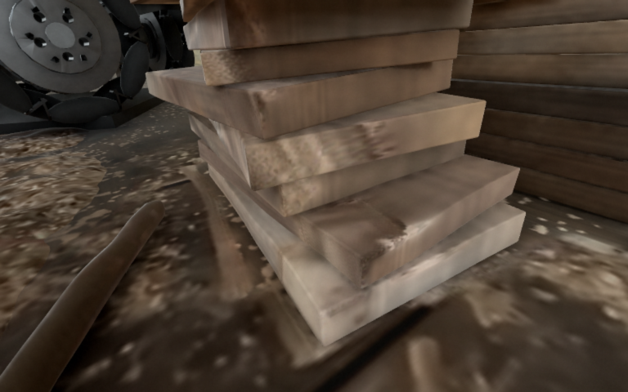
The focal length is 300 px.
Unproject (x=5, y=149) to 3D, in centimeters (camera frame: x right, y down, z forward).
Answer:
(-27.6, -4.1, 27.0)

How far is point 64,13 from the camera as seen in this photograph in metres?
0.300

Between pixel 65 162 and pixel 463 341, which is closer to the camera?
pixel 463 341

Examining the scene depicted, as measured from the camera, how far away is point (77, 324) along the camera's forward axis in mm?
84

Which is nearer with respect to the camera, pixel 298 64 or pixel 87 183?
pixel 298 64

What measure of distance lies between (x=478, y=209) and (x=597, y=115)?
0.072 metres

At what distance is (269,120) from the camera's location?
83 mm

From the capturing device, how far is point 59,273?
0.387 ft

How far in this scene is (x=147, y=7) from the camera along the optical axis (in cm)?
43.6

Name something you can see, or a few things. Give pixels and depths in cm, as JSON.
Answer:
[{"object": "wooden shingle", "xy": [308, 283], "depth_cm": 8.7}, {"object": "brown stick", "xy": [74, 318], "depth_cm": 8.4}]

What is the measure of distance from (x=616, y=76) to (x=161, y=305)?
0.650ft

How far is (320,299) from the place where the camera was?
0.081 metres

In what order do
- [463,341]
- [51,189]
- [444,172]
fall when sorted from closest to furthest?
[463,341] < [444,172] < [51,189]

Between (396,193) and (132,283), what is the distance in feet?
0.332

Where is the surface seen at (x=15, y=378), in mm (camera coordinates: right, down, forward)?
(-66, 41, 67)

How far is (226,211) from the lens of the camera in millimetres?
157

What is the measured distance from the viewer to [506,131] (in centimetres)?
15.8

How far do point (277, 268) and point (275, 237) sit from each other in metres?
0.011
